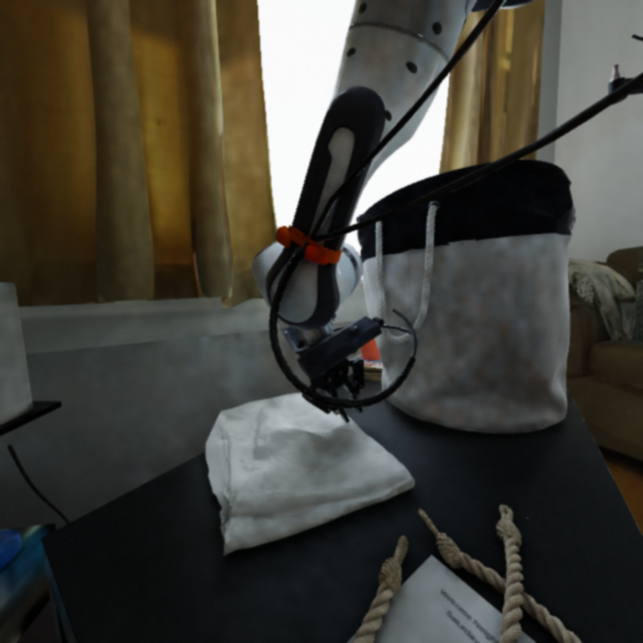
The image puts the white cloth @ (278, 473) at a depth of 0.382 metres.
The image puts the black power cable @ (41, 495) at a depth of 0.509 metres.
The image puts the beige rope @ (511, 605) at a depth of 0.205 metres.
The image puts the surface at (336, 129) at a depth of 0.251 metres.
